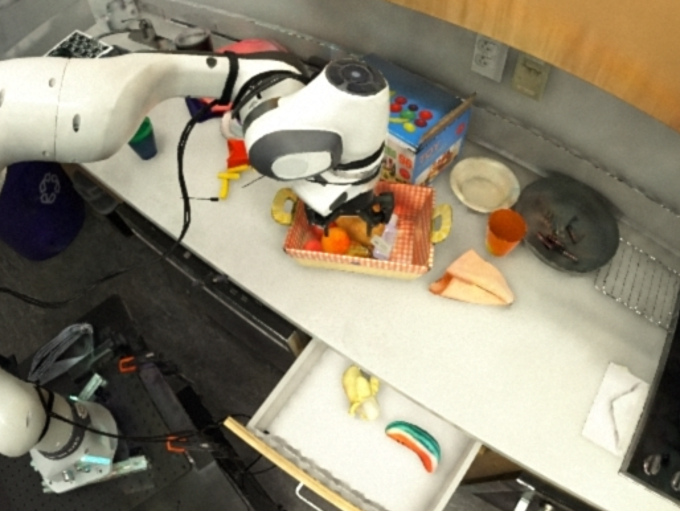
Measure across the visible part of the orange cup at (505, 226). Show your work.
True size ≈ 9.1 cm
Edge pixels: (486, 246), (518, 214)
Size in pixels = √((518 − 486)² + (246 − 214)²) = 45 px
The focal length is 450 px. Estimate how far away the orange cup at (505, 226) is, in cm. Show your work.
Depth = focal length × true size ÷ size in pixels = 450 × 9.1 ÷ 45 = 91.0 cm
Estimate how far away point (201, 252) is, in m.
0.91
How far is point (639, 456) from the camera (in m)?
0.68
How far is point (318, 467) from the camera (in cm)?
84.6
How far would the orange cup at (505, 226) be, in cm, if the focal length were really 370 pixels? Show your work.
Depth = focal length × true size ÷ size in pixels = 370 × 9.1 ÷ 45 = 74.8 cm
